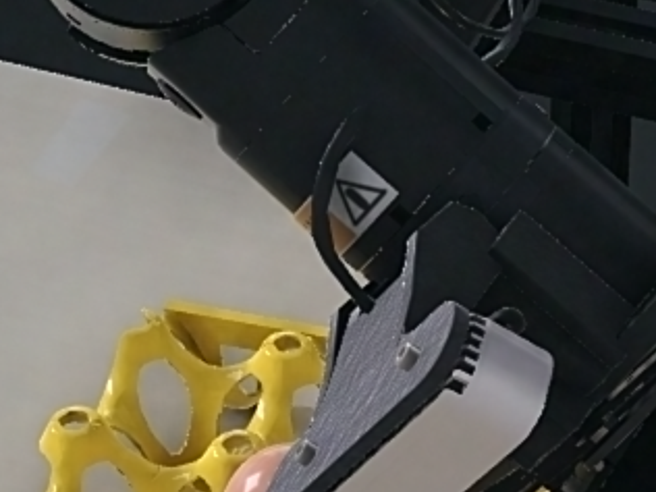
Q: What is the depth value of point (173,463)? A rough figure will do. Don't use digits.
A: Ninety-two centimetres
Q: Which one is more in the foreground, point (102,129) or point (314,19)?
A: Point (314,19)
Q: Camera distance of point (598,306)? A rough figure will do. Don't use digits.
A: Sixty-six centimetres
